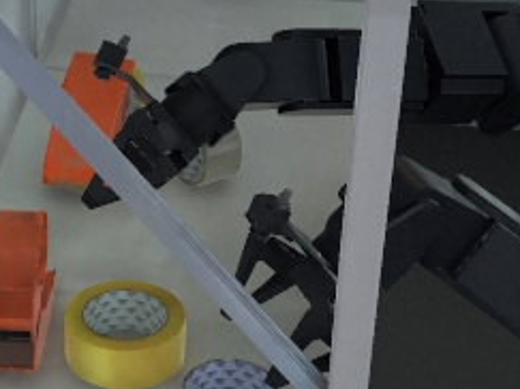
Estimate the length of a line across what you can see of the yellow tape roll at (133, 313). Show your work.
True size ~ 11.1 cm
Edges: (64, 335), (186, 335)
Size in the image = 186 - 64 = 122 px
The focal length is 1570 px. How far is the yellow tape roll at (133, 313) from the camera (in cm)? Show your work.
Distance from the camera = focal length * true size / size in the image = 1570 * 11.1 / 122 = 142.8 cm
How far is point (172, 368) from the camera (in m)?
1.435
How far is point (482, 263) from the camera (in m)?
1.304
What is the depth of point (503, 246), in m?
1.297
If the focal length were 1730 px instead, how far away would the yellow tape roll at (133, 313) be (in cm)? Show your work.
Distance from the camera = focal length * true size / size in the image = 1730 * 11.1 / 122 = 157.4 cm
